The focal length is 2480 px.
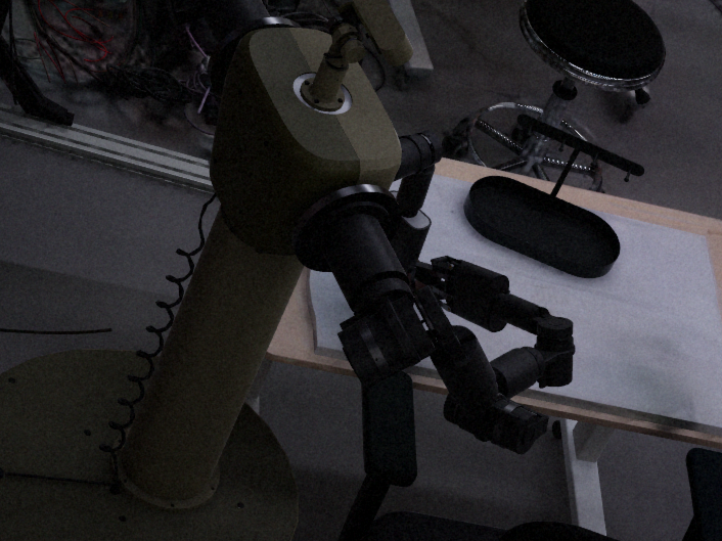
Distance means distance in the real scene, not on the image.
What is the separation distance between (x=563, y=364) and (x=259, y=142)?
0.680 m

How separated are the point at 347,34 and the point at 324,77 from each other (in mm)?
79

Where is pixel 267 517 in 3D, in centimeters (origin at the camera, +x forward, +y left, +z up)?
(421.9, 15.9, -42.1)

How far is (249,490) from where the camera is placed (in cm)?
425.0

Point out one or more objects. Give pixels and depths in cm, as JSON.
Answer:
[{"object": "black stand", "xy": [554, 242], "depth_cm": 452.5}]

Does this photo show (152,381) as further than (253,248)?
Yes

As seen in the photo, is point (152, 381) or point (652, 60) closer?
point (152, 381)

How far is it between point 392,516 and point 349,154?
0.852 metres

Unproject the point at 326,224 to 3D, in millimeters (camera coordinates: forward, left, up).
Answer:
(3560, 49, 66)

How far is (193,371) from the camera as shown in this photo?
395.9 centimetres

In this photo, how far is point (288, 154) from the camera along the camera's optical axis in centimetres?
356.6

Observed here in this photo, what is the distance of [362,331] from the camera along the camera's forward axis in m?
3.464

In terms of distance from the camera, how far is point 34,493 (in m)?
4.088

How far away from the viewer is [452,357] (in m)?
3.543

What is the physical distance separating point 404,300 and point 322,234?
0.597 ft

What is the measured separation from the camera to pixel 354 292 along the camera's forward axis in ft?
11.548

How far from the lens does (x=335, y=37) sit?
357.9 centimetres

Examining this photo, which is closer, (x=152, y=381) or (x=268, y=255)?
(x=268, y=255)
